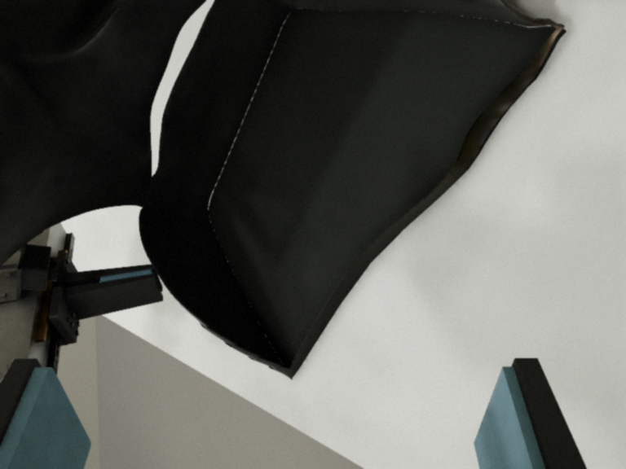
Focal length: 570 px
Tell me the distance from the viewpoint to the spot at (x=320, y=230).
39.8 cm.
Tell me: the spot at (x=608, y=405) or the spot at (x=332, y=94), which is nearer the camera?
The spot at (x=608, y=405) sits closer.
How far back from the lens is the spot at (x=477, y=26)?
I'd say 29.7 cm.
